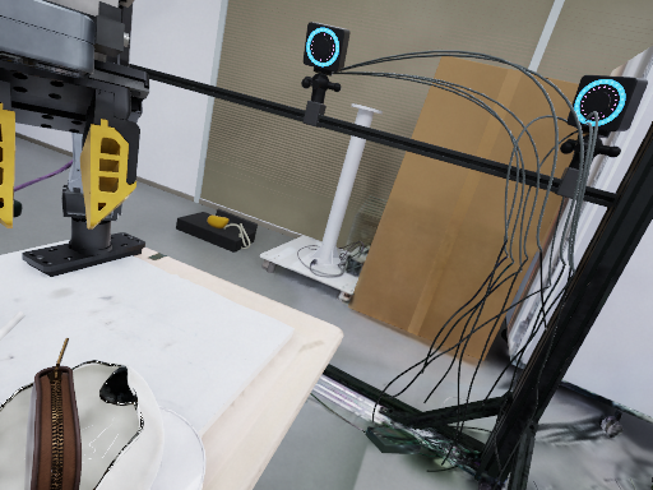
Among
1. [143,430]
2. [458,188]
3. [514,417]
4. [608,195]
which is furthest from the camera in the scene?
[458,188]

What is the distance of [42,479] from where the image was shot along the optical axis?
233 millimetres

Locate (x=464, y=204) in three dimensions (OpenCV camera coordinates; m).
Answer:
(0.683, -0.198, 1.820)

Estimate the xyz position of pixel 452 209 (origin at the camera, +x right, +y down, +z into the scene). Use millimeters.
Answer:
(629, -176, 1846)

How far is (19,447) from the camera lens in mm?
312

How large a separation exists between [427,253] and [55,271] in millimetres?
1646

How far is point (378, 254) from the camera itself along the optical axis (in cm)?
202.1

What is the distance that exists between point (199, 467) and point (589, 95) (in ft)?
3.82

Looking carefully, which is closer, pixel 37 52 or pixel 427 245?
pixel 37 52

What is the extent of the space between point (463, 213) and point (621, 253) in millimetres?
888

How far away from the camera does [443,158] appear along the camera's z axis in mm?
1142

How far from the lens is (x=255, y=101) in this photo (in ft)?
4.52

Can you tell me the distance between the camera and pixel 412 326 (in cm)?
205.4

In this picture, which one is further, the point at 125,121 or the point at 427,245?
the point at 427,245

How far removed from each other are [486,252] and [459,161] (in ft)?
2.85

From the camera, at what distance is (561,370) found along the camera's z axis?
1.07 m

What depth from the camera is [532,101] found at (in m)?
1.63

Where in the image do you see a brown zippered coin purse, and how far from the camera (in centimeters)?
(59,435), 24.2 centimeters
